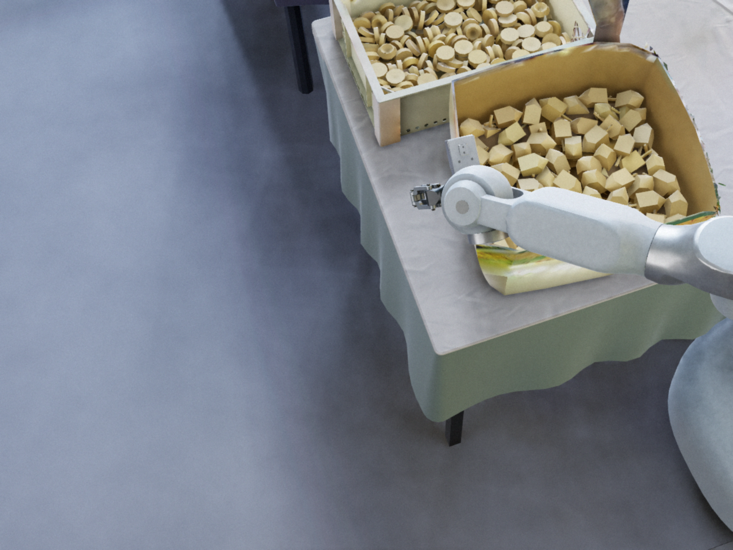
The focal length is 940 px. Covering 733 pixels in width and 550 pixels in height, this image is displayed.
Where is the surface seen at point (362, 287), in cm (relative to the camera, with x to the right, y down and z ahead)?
(-1.0, 3.5, 255.3)

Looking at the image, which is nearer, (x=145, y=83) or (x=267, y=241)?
(x=267, y=241)

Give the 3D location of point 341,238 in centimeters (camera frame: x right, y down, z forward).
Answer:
(-7.0, -10.4, 263.6)

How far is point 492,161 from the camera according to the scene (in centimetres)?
169.8

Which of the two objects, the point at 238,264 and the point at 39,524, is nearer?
the point at 39,524

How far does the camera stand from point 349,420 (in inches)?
93.13

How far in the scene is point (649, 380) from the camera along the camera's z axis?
7.775 ft

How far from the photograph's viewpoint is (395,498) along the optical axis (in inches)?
88.93

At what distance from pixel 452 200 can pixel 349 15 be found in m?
0.721

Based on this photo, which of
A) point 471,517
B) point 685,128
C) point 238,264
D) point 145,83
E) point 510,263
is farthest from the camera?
point 145,83

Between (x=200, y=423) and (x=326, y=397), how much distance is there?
327 mm

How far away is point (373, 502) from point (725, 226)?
4.526ft

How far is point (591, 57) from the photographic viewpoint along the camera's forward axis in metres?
1.703

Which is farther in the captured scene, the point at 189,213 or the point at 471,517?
the point at 189,213

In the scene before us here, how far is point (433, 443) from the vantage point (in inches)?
91.40

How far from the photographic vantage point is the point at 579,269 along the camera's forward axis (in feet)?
5.212

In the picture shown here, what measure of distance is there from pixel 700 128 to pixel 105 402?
1586mm

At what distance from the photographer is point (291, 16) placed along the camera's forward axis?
2.596 metres

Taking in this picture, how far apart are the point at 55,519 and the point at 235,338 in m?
0.629

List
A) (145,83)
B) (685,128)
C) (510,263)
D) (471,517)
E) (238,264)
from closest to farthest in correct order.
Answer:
1. (510,263)
2. (685,128)
3. (471,517)
4. (238,264)
5. (145,83)

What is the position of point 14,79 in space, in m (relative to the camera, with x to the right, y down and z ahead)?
(-1.133, -0.627, 3.008)

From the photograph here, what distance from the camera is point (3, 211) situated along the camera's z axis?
2.752m

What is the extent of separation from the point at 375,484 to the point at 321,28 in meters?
1.081
